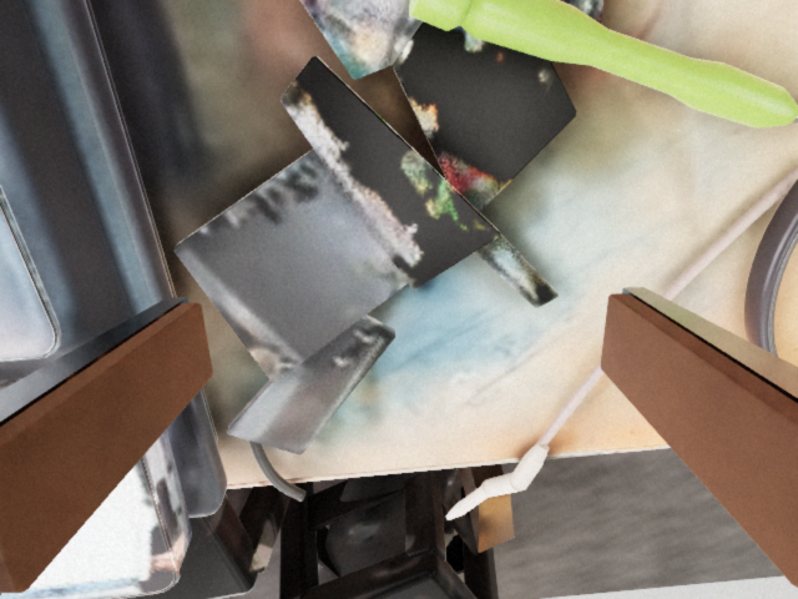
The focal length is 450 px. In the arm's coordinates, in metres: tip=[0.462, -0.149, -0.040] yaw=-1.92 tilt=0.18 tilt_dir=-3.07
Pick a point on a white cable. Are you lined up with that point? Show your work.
White cable: pixel (510, 486)
Going straight down, the gripper lands at: (391, 241)
Offset right in the picture ~ 0.047 m
Offset up in the picture ~ -0.117 m
Picture right, in the arm's axes = (cos(yaw), sin(yaw)) = (cos(-1.92), sin(-1.92)) = (-0.342, -0.940)
Picture up, in the arm's axes = (-sin(yaw), cos(yaw)) = (0.940, -0.342)
Move = offset right * picture right + offset up * picture up = 0.047 * (-0.342, -0.940) + (-0.117) * (0.940, -0.342) = (-0.126, -0.004) m
Target = tip + move = (0.462, -0.149) + (-0.126, -0.004) = (0.336, -0.153) m
Distance to move = sqrt((-0.126)**2 + (-0.004)**2) = 0.126 m
Lined up (within 0.02 m)? 0.126 >= 0.02, so no
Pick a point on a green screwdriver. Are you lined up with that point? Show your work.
Green screwdriver: pixel (690, 77)
Going straight down, the gripper lands at: (391, 241)
Offset right in the picture ~ 0.078 m
Offset up in the picture ~ 0.039 m
Picture right, in the arm's axes = (cos(yaw), sin(yaw)) = (cos(-1.92), sin(-1.92)) = (-0.342, -0.940)
Picture up, in the arm's axes = (-sin(yaw), cos(yaw)) = (0.940, -0.342)
Move = offset right * picture right + offset up * picture up = 0.078 * (-0.342, -0.940) + 0.039 * (0.940, -0.342) = (0.010, -0.087) m
Target = tip + move = (0.462, -0.149) + (0.010, -0.087) = (0.472, -0.236) m
Distance to move = sqrt(0.010**2 + (-0.087)**2) = 0.088 m
Lined up (within 0.02 m)? 0.088 >= 0.02, so no
